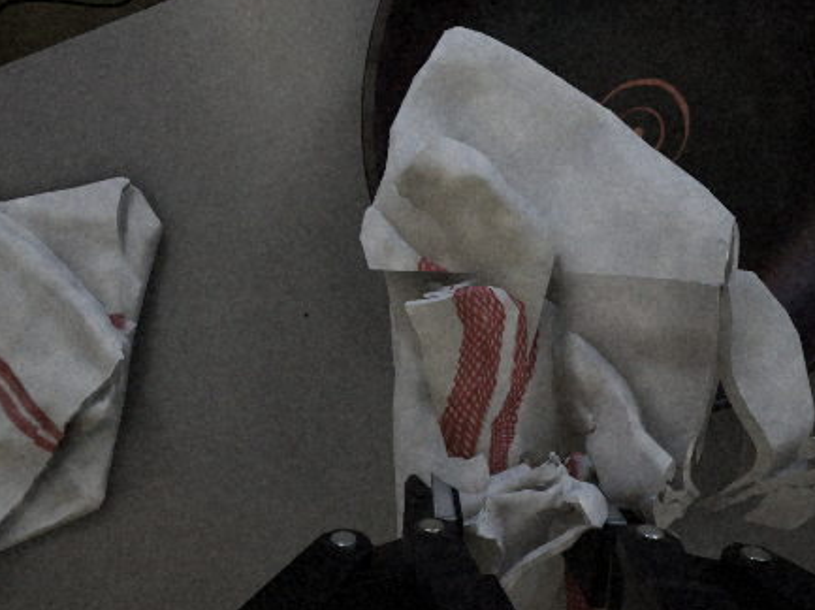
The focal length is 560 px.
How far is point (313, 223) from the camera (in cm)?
34.8
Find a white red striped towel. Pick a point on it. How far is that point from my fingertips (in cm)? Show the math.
Where the fingertips would meet: pixel (498, 488), depth ≈ 16.4 cm
White red striped towel: pixel (511, 345), depth ≈ 13.7 cm
Ahead = object depth - fingertip depth = 13.7 - 16.4 = -2.7 cm
Right of the fingertips ≈ -0.2 cm
Down from the fingertips ≈ -4.1 cm
Distance = sqrt(ahead^2 + right^2 + down^2) = sqrt((-2.7)^2 + (-0.2)^2 + (-4.1)^2) = 4.9 cm
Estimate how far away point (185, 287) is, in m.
0.357
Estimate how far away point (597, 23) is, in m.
0.315
